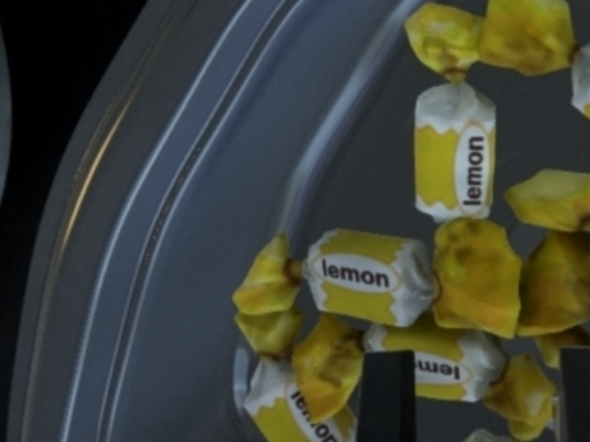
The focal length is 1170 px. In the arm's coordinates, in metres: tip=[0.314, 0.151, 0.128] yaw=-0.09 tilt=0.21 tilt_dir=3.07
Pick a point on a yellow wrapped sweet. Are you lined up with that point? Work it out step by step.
Yellow wrapped sweet: at (447, 184)
Where the gripper would land: (539, 260)
Error right in the image ≈ -0.016 m
Error up in the image ≈ 0.016 m
Image right, in the arm's axes = (cos(yaw), sin(yaw)) = (cos(-0.09), sin(-0.09)) = (0.996, -0.090)
Image up, in the arm's axes = (-sin(yaw), cos(yaw)) = (0.090, 0.996)
Move = error right * image right + error up * image up = -0.016 * (0.996, -0.090) + 0.016 * (0.090, 0.996) = (-0.014, 0.017) m
Goal = tip + move = (0.314, 0.151) + (-0.014, 0.017) = (0.300, 0.168) m
Length of the move = sqrt((-0.014)^2 + 0.017^2) = 0.022 m
Lined up (within 0.02 m)? 0.022 >= 0.02, so no
